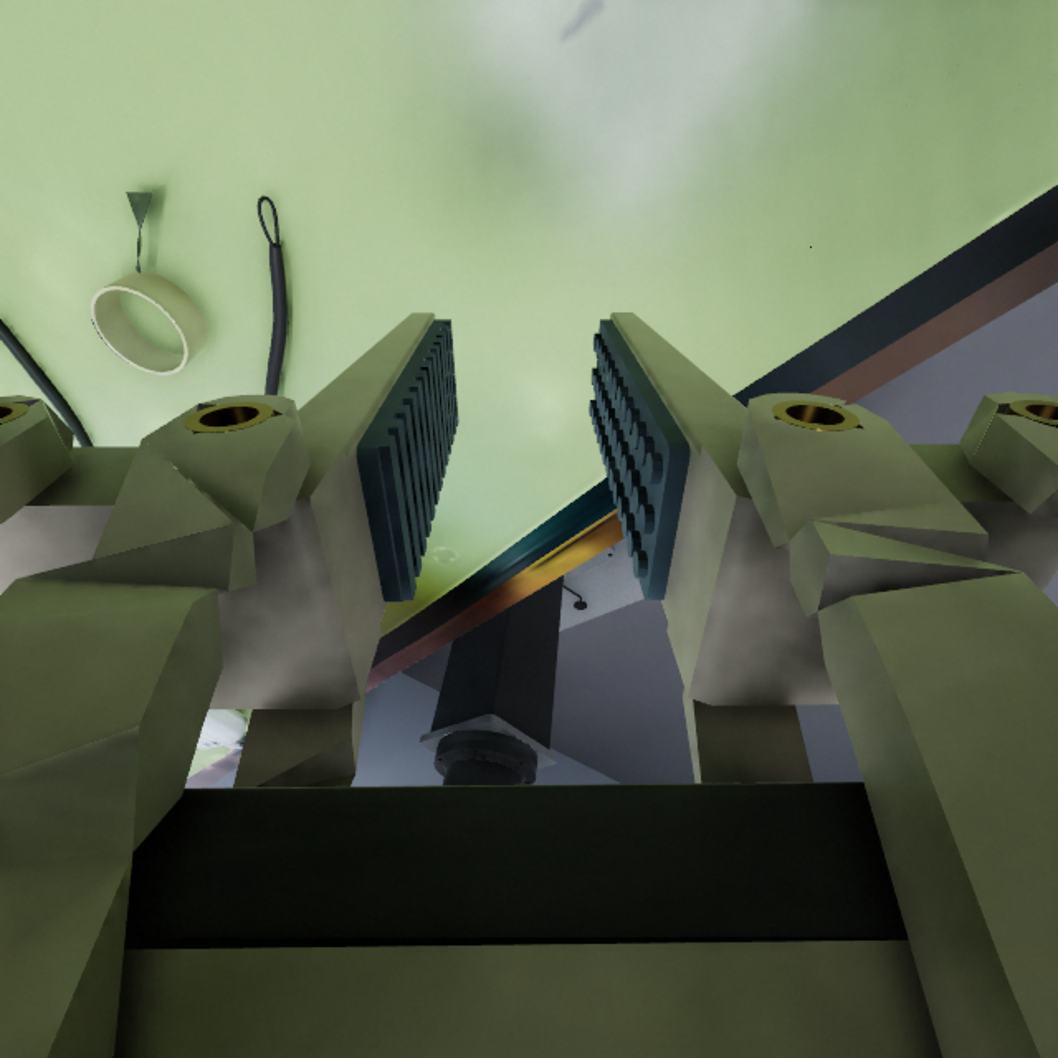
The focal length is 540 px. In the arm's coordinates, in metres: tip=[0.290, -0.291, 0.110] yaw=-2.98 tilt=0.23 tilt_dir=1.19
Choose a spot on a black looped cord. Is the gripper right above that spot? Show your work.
Black looped cord: at (276, 281)
Going straight down, the gripper lands at: (569, 178)
Gap right in the picture: about -0.127 m
Gap up in the picture: about -0.041 m
Picture right, in the arm's axes = (cos(yaw), sin(yaw)) = (cos(-2.98), sin(-2.98)) = (-0.987, -0.161)
Picture up, in the arm's axes = (-sin(yaw), cos(yaw)) = (0.161, -0.987)
Move = gap right * picture right + gap up * picture up = -0.127 * (-0.987, -0.161) + (-0.041) * (0.161, -0.987) = (0.119, 0.061) m
Target = tip + move = (0.290, -0.291) + (0.119, 0.061) = (0.409, -0.230) m
Length of the move = sqrt(0.119^2 + 0.061^2) = 0.134 m
Lined up (within 0.02 m)? 0.134 >= 0.02, so no
